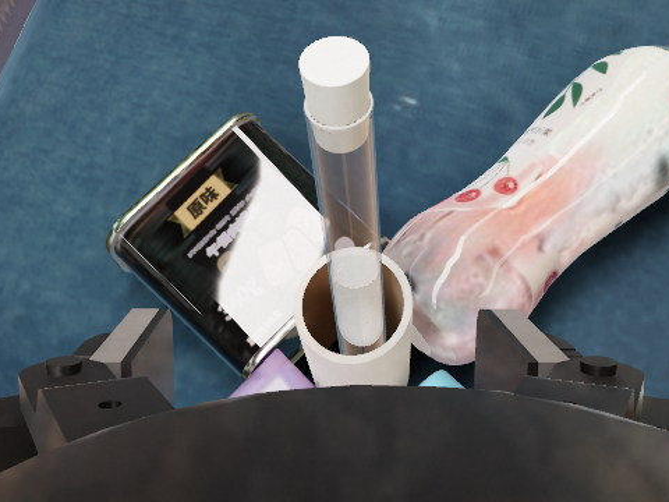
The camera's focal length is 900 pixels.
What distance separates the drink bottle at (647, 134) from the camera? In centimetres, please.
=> 39.5 centimetres
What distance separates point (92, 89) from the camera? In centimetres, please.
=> 49.5 centimetres
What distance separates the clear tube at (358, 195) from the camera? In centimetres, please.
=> 28.5 centimetres
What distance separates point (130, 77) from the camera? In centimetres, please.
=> 49.6 centimetres
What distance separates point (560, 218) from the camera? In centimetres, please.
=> 39.1 centimetres
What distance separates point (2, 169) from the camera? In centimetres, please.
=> 48.0 centimetres
